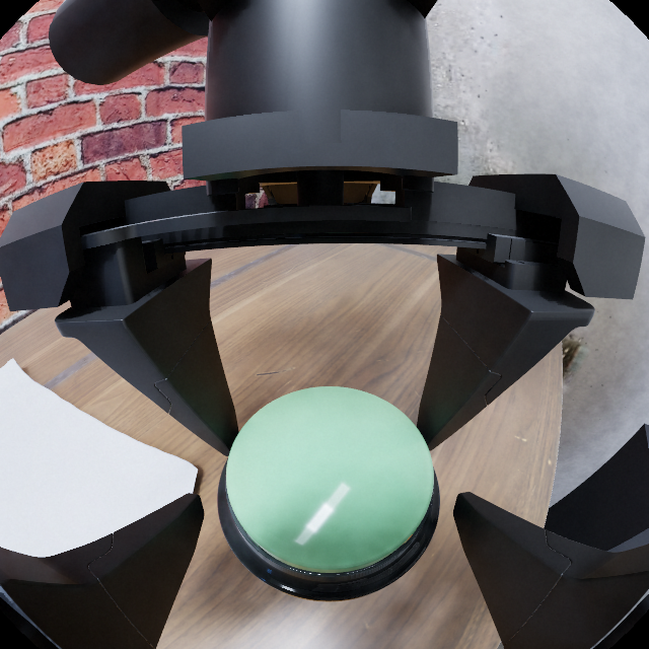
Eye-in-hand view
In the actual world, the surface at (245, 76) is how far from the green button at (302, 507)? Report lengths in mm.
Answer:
100
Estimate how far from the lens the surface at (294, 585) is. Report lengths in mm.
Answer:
71
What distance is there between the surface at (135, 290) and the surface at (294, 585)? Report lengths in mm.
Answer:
101
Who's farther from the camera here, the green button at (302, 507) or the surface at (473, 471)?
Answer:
surface at (473, 471)
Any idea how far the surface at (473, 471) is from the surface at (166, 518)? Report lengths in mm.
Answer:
214
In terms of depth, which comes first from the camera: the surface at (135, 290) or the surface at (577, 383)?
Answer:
surface at (135, 290)
